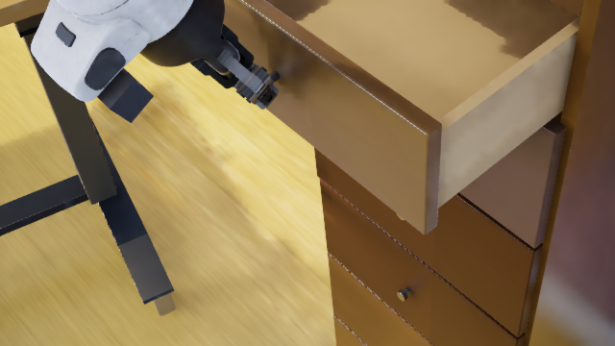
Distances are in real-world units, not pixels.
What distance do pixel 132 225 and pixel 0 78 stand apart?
2.571 ft

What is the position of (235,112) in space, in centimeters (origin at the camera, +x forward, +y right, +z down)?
(222.9, -17.3, -14.5)

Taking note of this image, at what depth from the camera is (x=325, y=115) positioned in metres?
0.76

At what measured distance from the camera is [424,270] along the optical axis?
3.836 ft

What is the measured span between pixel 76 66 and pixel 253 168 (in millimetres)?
1498

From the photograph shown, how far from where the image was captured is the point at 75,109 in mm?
1686

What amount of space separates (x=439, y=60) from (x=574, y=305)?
430 millimetres

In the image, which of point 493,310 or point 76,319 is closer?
point 493,310

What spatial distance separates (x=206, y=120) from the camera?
222.0cm

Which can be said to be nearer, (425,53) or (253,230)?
(425,53)

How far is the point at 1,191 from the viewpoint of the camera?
212.0 cm

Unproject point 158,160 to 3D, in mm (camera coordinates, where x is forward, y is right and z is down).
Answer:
(2145, -348, -28)

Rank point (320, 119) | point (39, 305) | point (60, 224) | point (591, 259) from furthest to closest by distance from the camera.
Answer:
1. point (60, 224)
2. point (39, 305)
3. point (591, 259)
4. point (320, 119)

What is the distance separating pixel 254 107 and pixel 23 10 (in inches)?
41.96

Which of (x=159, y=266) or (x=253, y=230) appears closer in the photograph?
(x=159, y=266)

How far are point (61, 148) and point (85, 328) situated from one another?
1.702ft

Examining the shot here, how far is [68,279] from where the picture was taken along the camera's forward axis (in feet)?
6.38

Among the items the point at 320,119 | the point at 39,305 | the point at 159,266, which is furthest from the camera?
the point at 39,305

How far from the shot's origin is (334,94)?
0.73 m

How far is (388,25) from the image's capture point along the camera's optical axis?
2.952ft

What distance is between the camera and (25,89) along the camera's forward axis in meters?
2.34

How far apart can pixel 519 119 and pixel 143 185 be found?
144.2 centimetres

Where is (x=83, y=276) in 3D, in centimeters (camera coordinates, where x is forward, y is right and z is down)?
(194.6, -47.4, 21.8)
